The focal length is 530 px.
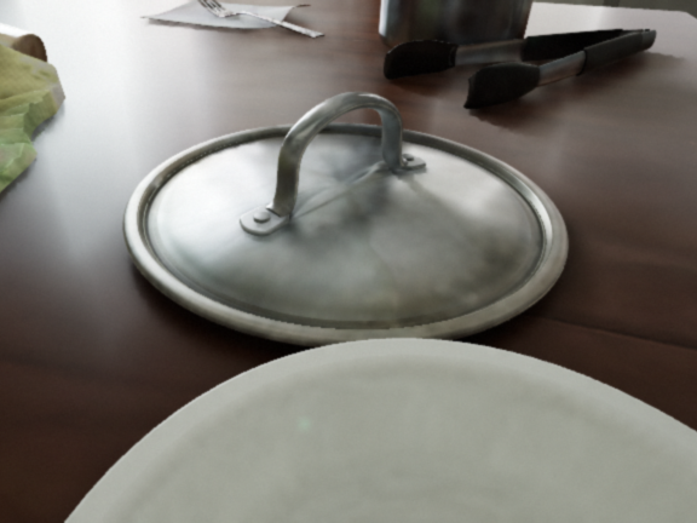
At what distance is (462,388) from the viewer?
12.0 cm

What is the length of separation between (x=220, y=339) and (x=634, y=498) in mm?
118

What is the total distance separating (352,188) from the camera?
23.5 cm

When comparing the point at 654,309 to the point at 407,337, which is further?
the point at 654,309

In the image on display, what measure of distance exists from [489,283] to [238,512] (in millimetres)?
123

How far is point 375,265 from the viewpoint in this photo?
19.3 centimetres

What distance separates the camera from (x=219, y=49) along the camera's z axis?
0.493 metres

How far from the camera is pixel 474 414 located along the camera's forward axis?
0.396 feet

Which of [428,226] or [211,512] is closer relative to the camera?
[211,512]

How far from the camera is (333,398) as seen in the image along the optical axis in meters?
0.116

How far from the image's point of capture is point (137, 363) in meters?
0.158

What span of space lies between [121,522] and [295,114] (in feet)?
0.991

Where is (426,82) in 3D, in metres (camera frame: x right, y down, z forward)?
(0.062, -0.143, 0.426)

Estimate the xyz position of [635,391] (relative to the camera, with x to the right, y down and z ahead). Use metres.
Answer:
(0.085, 0.039, 0.164)

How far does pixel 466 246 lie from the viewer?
0.688 ft

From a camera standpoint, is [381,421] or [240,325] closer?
[381,421]

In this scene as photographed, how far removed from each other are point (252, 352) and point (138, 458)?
2.85 inches
